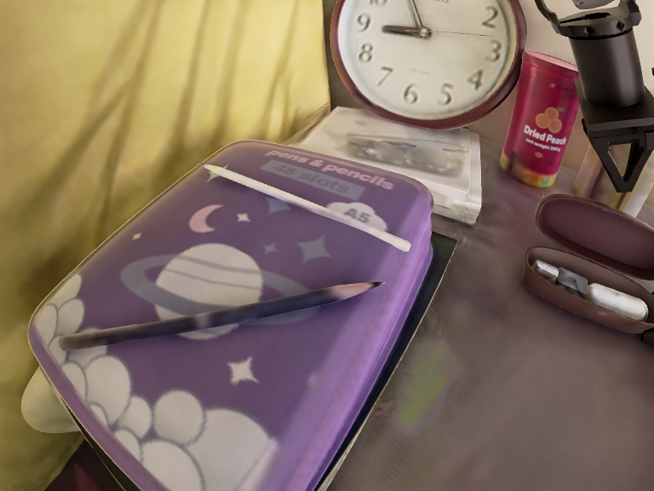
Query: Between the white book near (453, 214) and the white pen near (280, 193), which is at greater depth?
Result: The white book
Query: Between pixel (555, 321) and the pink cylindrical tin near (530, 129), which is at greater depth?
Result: The pink cylindrical tin near (530, 129)
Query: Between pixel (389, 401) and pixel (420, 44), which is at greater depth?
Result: Pixel (420, 44)
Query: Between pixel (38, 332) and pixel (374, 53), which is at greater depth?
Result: Pixel (374, 53)
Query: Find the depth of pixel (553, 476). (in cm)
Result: 12.9 cm
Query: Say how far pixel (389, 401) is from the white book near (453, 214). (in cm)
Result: 19.1 cm
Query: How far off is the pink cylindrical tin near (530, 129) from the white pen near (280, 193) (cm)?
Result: 30.1 cm
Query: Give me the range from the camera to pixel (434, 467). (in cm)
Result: 14.9 cm
